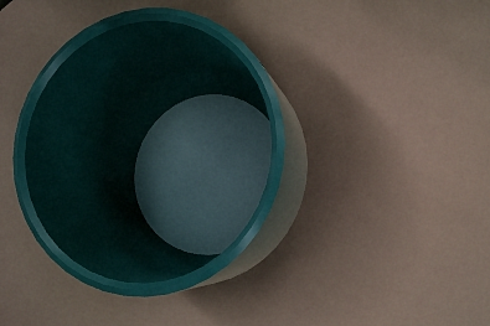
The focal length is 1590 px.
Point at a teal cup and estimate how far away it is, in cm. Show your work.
Location: (138, 94)
Edges: (15, 186), (296, 115)
Span in the image = √((296 − 15)² + (186 − 115)²) = 290 px
Physical span ≈ 6.6 cm
Depth = focal length × physical span / span in the image = 1590 × 6.6 / 290 = 36.2 cm
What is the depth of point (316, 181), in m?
0.39
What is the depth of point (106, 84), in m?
0.38
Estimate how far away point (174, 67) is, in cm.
38.6
